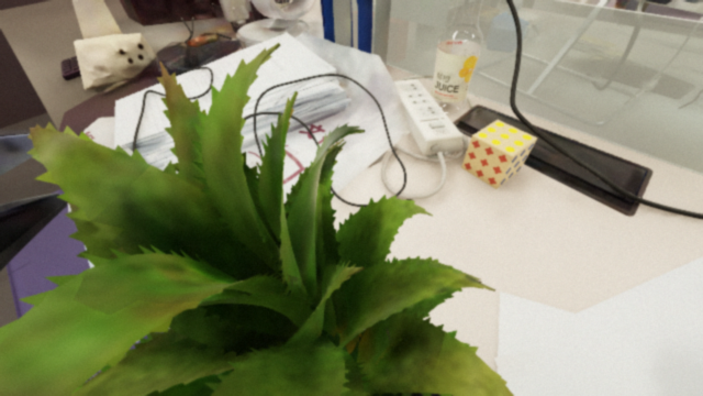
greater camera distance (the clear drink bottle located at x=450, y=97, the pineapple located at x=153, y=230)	The clear drink bottle.
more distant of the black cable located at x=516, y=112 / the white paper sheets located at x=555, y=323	The black cable.
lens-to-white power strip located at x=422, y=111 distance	44 cm.
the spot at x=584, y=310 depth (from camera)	27 cm.
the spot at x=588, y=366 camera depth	24 cm.
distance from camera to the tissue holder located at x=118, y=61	59 cm.
